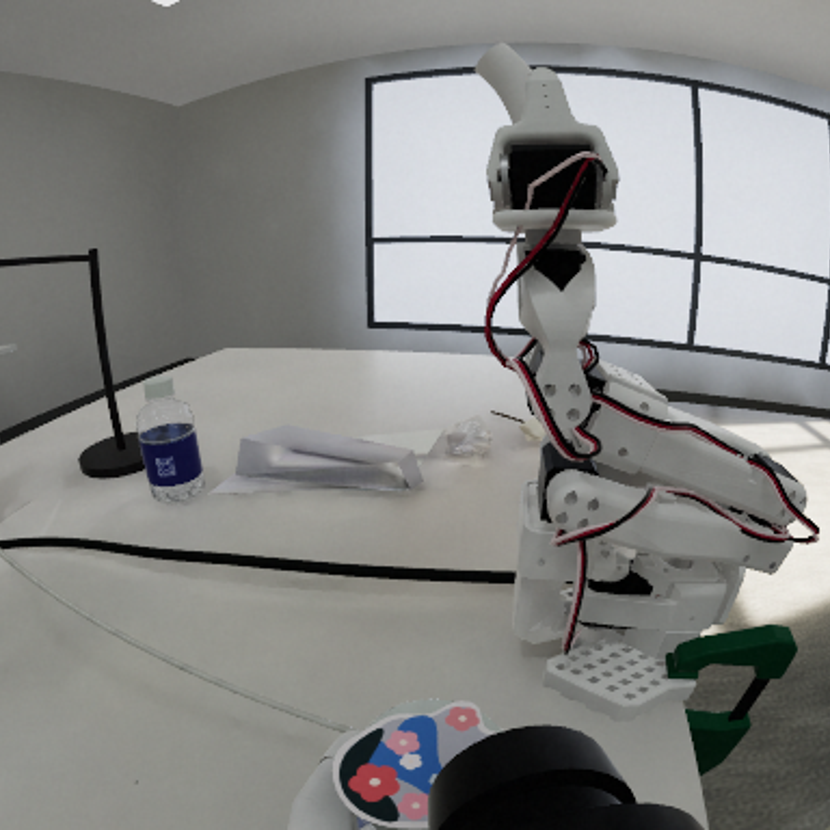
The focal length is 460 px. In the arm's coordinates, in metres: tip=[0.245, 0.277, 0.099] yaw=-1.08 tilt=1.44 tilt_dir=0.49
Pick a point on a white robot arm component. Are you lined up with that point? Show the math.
White robot arm component: at (547, 89)
Going straight down, the gripper lands at: (420, 748)
Gap right in the image ≈ 0.050 m
Gap up in the image ≈ 0.111 m
Image right, in the arm's axes = (cos(yaw), sin(yaw)) = (cos(-1.08), sin(-1.08)) = (0.471, -0.882)
Image up, in the arm's axes = (-sin(yaw), cos(yaw)) = (0.882, 0.471)
Move = gap right * image right + gap up * image up = 0.050 * (0.471, -0.882) + 0.111 * (0.882, 0.471) = (0.121, 0.008) m
Target = tip + move = (0.245, 0.277) + (0.121, 0.008) = (0.366, 0.285) m
Length of the move = sqrt(0.121^2 + 0.008^2) = 0.121 m
Lined up (within 0.02 m)? 0.121 >= 0.02, so no
